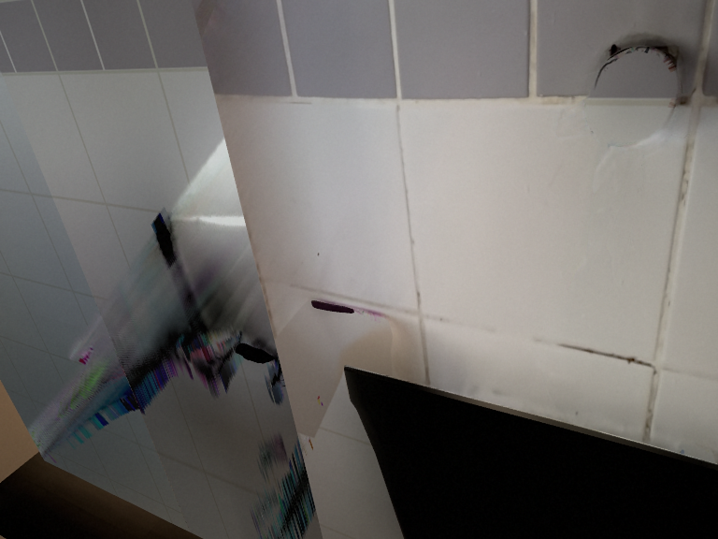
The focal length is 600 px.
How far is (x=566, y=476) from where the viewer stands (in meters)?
0.587

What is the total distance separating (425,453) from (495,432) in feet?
0.338

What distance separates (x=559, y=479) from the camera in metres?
0.594

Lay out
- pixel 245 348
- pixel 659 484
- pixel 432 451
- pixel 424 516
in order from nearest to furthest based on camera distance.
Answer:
pixel 659 484
pixel 432 451
pixel 424 516
pixel 245 348

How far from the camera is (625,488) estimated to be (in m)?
0.557

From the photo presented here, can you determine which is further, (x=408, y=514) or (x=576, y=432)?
(x=408, y=514)

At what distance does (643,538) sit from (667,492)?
0.072 m

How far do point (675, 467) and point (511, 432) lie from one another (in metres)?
0.145

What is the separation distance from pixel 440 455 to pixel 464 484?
0.043 m

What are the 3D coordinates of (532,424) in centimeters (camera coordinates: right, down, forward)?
(16.7, 14.9, 57.6)

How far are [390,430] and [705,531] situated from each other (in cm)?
31.8

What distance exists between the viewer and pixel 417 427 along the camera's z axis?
2.170 ft

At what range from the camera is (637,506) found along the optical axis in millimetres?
561

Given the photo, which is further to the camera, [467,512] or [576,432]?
[467,512]

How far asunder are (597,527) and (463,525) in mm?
164

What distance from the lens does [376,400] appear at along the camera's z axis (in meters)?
0.674

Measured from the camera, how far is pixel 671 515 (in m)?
0.546

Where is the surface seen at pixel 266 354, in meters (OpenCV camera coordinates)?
(-0.148, 0.136, 0.959)

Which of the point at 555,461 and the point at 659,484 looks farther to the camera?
the point at 555,461

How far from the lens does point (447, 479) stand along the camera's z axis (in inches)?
26.78

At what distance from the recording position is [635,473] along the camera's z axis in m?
0.543

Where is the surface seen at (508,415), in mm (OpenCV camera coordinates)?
(146, 142, 585)

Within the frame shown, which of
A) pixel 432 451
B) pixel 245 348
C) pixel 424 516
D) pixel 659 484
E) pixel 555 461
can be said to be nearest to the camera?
pixel 659 484
